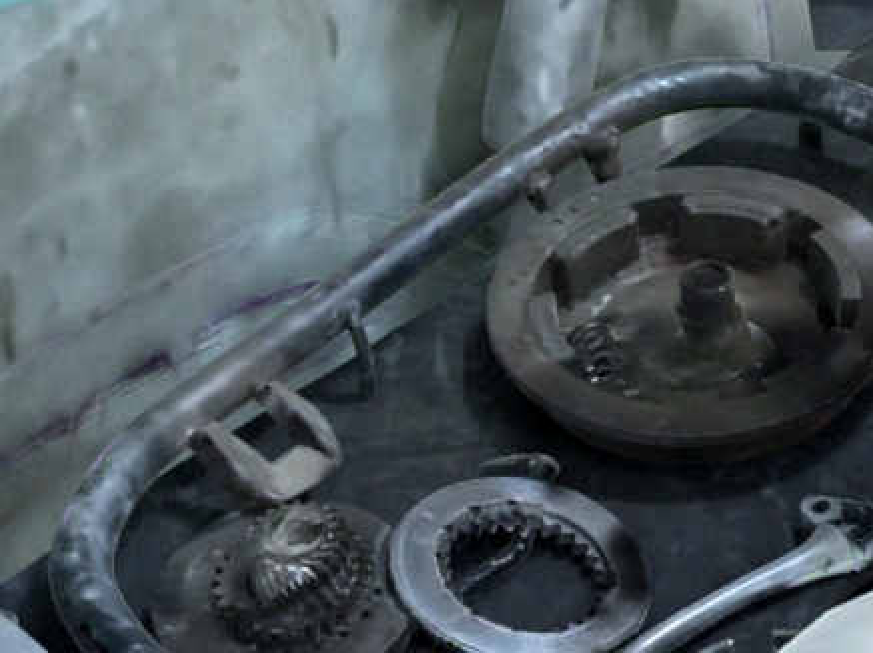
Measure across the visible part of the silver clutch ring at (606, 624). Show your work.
Physical size ≈ 9.7 cm
Opposite edges: (390, 565), (646, 565)
Size in pixels = 646 − 390 = 256 px
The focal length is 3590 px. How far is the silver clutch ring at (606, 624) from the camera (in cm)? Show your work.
Depth = focal length × physical size ÷ size in pixels = 3590 × 9.7 ÷ 256 = 136.0 cm
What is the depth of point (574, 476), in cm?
140.4
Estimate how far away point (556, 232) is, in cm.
147.3
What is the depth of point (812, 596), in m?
1.35
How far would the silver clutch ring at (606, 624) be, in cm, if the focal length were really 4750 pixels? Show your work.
Depth = focal length × physical size ÷ size in pixels = 4750 × 9.7 ÷ 256 = 180.0 cm
